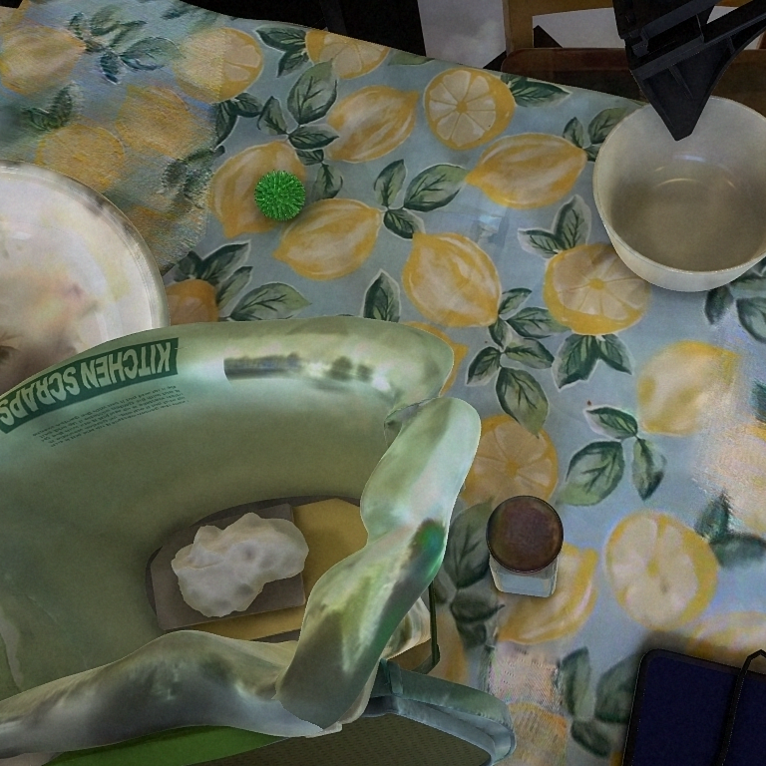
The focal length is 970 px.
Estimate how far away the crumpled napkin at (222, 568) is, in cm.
60.5
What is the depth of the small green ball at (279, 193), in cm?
73.7
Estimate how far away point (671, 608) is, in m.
0.65
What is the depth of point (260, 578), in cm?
60.5
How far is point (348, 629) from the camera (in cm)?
40.4
